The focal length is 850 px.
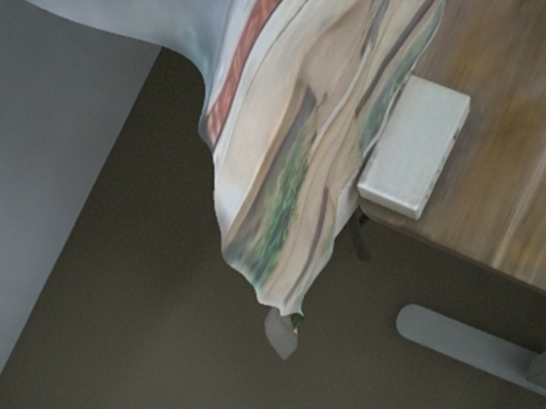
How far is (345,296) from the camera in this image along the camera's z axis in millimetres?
1810

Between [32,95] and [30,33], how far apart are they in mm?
128

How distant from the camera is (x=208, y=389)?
5.932ft

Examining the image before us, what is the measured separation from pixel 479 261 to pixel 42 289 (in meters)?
1.255

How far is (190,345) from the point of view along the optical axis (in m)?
1.838

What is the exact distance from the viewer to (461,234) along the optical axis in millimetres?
934

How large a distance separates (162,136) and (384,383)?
2.451 feet

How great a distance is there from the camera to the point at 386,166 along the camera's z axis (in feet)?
3.013

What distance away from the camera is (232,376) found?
1.807 metres

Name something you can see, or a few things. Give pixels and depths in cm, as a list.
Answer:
- white power socket box [428, 136]: 91.8 cm

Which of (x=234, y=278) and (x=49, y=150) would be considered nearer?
(x=49, y=150)

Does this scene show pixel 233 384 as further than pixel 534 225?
Yes

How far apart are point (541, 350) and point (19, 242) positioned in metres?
1.088

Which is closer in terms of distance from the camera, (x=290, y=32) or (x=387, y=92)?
(x=290, y=32)

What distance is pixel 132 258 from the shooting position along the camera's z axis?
6.263 feet

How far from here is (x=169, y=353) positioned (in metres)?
1.842

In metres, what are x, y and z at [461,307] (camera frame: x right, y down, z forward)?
(0.387, 0.211, 1.766)

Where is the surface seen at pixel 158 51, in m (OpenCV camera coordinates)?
(-0.272, -0.362, 2.021)
